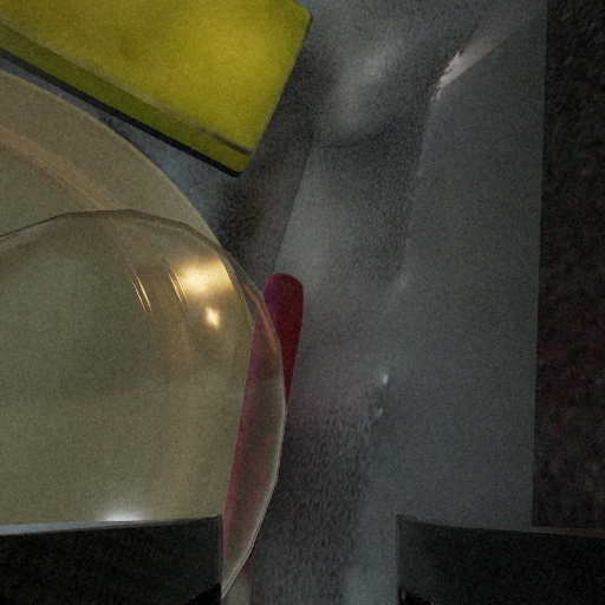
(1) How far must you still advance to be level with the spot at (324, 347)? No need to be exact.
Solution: 9 centimeters
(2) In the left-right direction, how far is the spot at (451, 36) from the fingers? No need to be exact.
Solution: Right: 6 centimeters
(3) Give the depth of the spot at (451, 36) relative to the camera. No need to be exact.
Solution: 17 centimeters
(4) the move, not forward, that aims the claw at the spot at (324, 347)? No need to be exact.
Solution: Right: 1 centimeter, then up: 4 centimeters
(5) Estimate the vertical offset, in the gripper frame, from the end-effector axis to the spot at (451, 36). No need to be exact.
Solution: Up: 17 centimeters
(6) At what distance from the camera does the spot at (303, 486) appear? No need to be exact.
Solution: 14 centimeters
